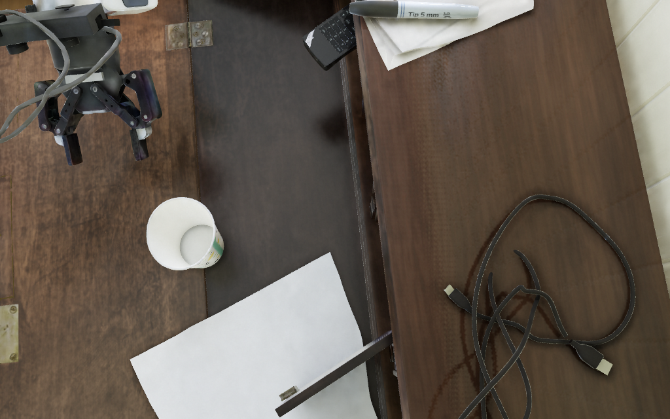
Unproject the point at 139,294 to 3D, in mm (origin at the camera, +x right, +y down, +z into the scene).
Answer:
(-271, 118, 897)

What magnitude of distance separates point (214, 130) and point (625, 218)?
566 millimetres

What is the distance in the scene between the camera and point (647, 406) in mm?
610

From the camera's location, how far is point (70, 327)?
0.893 meters

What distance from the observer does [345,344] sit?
0.874 meters

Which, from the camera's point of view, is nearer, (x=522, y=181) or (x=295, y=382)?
(x=522, y=181)

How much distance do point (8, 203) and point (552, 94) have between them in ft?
2.476

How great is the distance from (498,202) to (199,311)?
17.62 inches

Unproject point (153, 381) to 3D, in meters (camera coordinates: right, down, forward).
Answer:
(-0.244, 0.231, 0.868)

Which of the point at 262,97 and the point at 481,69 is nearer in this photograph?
the point at 481,69

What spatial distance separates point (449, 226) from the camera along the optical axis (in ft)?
2.126

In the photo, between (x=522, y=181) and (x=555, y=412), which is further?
(x=522, y=181)

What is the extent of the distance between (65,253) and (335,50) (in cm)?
47.7

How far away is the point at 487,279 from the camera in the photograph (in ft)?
2.088

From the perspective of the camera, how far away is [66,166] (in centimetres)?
94.1

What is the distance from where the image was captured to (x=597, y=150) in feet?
2.173

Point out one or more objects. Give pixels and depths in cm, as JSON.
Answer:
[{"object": "small open cabinet door", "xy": [361, 354], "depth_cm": 64.8}, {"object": "dark cable", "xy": [584, 349], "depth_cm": 61.1}, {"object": "coffee cup", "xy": [197, 245], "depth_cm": 89.8}]

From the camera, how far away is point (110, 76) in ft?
2.433
